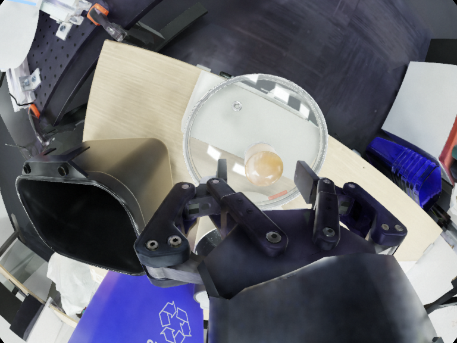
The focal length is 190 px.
What advance is still needed to bring the fingertips level with pixel column 218, row 78? Roughly is fine.
Around 6 cm
Give me the fingertip distance to the black bin @ column 72, row 209. Roughly is fine.
Around 30 cm
State the lateral offset of pixel column 218, row 78 with respect to the gripper tips. Roughly is fine.
4 cm left
Quick sanity check: is pixel column 142, row 153 closer than 8 cm to the end effector tips? Return a boolean.
False
Along the direction of approach, how far does pixel column 153, row 141 lie ahead of the tips? Roughly is fine.
Around 8 cm
Please tell me how far I should go up or down in the gripper's frame to center on pixel column 218, row 78. Roughly is fine.
8 cm up
What's the lateral misalignment of pixel column 153, row 141 relative to the jaws? Roughly is fine.
13 cm left
